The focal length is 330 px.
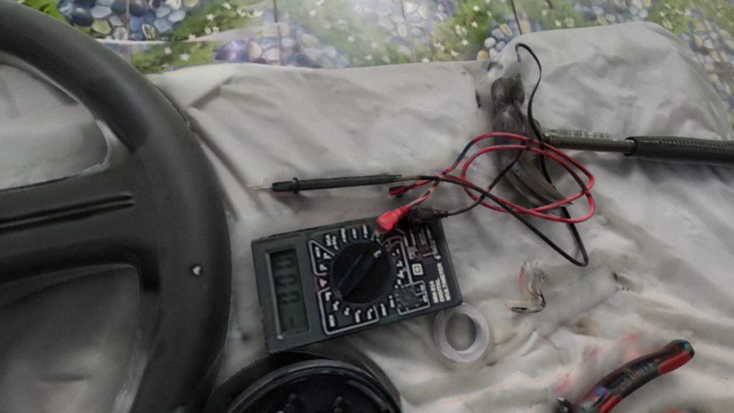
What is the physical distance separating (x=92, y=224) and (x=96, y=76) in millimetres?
95

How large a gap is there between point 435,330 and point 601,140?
21.4cm

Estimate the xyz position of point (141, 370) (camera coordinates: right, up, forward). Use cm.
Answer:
(-11.6, -8.4, 16.7)

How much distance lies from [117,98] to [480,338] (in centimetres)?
28.1

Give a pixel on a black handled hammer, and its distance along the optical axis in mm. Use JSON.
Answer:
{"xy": [652, 144], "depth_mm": 280}

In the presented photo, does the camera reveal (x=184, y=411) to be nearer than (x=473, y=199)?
Yes

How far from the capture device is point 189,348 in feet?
0.583

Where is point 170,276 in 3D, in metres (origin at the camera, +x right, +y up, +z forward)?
(-0.109, -0.039, 0.180)

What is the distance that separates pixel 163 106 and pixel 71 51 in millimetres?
59

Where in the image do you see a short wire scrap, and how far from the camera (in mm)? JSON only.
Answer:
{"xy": [526, 311], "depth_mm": 237}

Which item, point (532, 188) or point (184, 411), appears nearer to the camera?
point (184, 411)

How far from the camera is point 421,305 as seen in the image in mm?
210

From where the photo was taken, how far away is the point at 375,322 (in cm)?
20.3

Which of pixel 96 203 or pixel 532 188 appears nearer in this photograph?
pixel 96 203

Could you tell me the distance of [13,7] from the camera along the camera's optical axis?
0.208 meters

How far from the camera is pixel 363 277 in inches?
8.13

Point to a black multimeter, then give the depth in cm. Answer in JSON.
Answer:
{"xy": [367, 279], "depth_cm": 20.7}

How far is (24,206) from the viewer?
170 mm

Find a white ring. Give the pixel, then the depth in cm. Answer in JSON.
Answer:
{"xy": [439, 332], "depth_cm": 21.9}

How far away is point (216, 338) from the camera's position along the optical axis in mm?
192

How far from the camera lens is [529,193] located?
10.23 inches
